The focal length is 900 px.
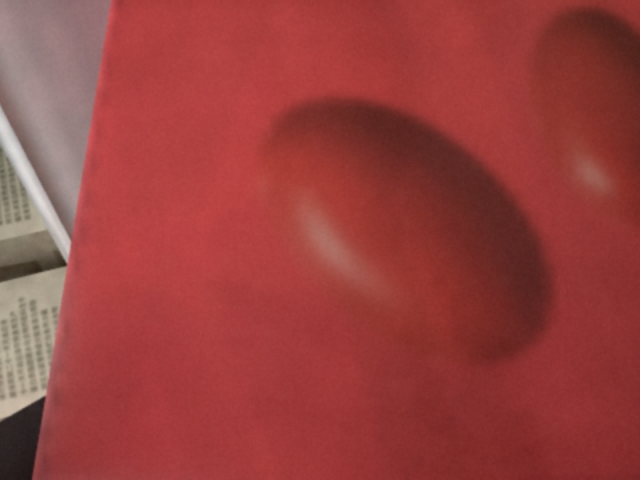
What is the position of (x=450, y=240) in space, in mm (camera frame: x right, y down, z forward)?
(10, 0, 71)

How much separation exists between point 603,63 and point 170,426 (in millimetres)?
49

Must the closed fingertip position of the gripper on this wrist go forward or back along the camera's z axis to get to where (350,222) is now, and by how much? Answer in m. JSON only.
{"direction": "back", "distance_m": 0.039}

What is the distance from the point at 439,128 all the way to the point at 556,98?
1.1 cm

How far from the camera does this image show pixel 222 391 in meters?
0.064

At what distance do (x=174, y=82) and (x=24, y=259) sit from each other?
0.417 m

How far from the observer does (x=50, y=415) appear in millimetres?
62

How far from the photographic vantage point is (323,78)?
0.249 ft

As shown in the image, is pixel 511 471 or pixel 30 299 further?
pixel 30 299

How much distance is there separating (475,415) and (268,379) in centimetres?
1.5

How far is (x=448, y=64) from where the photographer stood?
0.078 metres

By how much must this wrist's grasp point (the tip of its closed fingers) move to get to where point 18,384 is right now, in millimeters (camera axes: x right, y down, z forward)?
(-154, 50, 317)

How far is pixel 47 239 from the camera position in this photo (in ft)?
1.499

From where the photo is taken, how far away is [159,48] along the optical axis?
0.248 ft

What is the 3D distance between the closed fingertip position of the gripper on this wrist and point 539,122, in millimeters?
45

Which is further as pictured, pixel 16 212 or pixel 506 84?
pixel 16 212

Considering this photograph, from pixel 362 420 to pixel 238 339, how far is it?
0.035 ft

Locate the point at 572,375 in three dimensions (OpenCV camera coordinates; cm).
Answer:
(1.9, 1.0, 6.7)

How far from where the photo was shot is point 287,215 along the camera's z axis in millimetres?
70

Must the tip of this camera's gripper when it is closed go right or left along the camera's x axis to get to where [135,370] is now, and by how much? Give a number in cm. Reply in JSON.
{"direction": "left", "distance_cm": 2.4}

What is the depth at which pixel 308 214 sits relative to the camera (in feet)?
0.231

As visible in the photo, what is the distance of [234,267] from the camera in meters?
0.068

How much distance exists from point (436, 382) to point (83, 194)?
31 mm

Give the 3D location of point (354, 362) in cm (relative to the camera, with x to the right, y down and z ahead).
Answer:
(0.2, 0.9, 6.6)

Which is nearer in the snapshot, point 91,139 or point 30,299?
point 91,139
